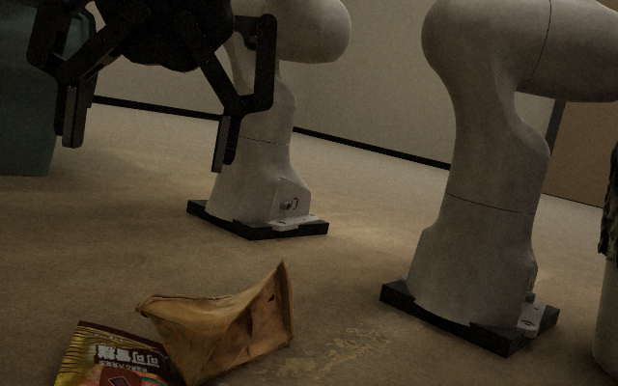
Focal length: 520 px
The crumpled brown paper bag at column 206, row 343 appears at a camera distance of 38.5 centimeters.
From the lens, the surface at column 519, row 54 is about 57.4 centimeters away.
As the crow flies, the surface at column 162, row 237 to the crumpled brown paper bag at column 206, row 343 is 40.8 centimeters.
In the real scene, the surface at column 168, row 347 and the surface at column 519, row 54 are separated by 46.8 centimeters, point to point.
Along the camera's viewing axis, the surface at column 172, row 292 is 57.5 centimeters out.
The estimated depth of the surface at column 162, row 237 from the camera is 76.6 centimeters.
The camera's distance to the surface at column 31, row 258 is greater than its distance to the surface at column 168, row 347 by 19.6 centimeters.
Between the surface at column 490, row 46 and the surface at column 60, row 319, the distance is 51.4 centimeters.
